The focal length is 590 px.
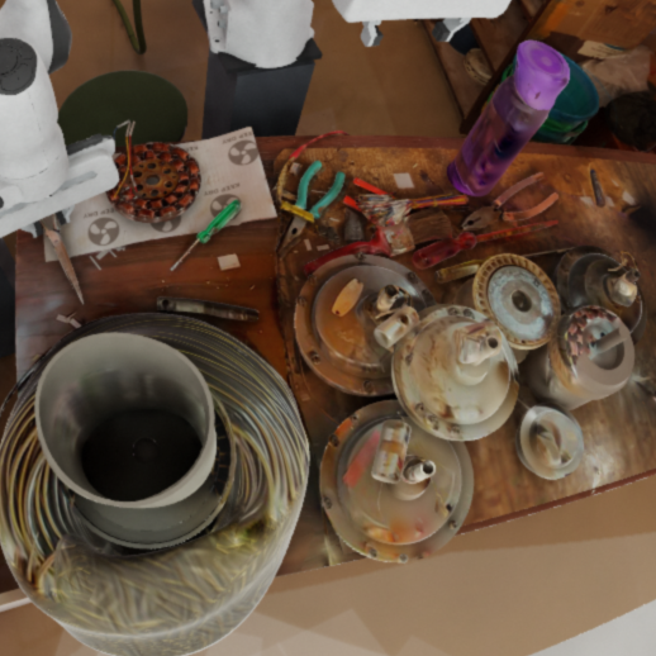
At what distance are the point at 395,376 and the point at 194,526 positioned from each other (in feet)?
0.921

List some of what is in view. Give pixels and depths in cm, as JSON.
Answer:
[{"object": "copper wound stator", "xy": [181, 170], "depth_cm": 79.0}, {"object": "motor housing", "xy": [569, 361], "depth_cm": 70.3}]

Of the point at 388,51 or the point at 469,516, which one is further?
the point at 388,51

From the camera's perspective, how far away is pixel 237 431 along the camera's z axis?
0.562 m

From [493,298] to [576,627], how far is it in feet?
4.130

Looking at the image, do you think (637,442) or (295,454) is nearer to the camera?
(295,454)

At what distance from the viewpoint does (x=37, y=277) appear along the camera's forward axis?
0.701 m

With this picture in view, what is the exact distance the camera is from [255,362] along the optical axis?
0.671 meters

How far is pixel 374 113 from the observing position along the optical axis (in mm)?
1982

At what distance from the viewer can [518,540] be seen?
1.524 meters

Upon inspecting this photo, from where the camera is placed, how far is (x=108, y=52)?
1.851m

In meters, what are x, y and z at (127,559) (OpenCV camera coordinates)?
(-0.183, 0.208, 0.489)

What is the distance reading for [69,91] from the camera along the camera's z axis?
1.755m

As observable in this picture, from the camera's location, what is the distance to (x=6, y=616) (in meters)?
1.168

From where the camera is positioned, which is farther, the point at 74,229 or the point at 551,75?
the point at 74,229

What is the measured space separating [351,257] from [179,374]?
0.405 m

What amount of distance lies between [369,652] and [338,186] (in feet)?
3.710

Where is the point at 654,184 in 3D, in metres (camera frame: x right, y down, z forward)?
(0.645, -0.293, 1.036)
